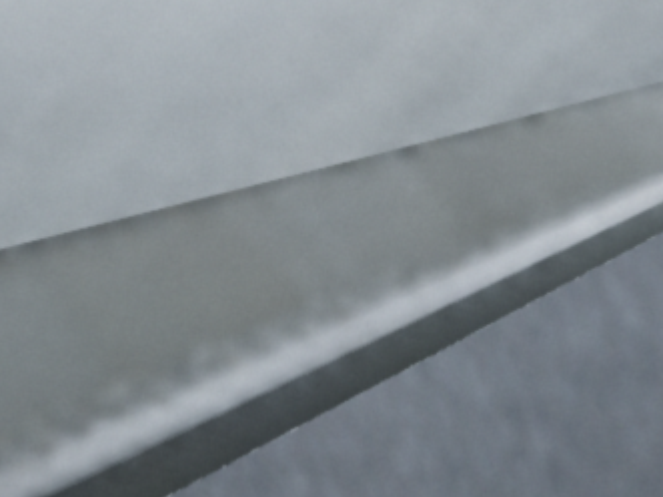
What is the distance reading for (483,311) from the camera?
28.4cm

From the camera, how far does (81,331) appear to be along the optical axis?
0.546ft

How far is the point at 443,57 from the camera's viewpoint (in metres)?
0.12

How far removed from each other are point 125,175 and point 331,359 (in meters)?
0.14

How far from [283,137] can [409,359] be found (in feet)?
0.47

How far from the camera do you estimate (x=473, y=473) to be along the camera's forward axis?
45.91 inches

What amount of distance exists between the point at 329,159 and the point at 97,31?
0.06 meters

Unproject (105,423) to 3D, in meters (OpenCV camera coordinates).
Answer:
(-0.021, 0.016, 0.164)

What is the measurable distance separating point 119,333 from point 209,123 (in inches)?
2.82

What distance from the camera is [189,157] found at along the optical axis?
106 mm

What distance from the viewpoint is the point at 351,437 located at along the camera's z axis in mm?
1203

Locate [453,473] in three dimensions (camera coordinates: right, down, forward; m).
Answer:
(0.081, 0.150, 1.173)

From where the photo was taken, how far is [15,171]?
0.287ft

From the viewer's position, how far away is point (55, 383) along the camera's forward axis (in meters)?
0.16

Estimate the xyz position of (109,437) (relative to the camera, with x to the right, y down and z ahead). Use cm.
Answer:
(-2.2, 1.8, 17.2)

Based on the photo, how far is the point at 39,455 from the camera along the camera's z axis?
0.15m

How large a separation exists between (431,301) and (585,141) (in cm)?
6.4
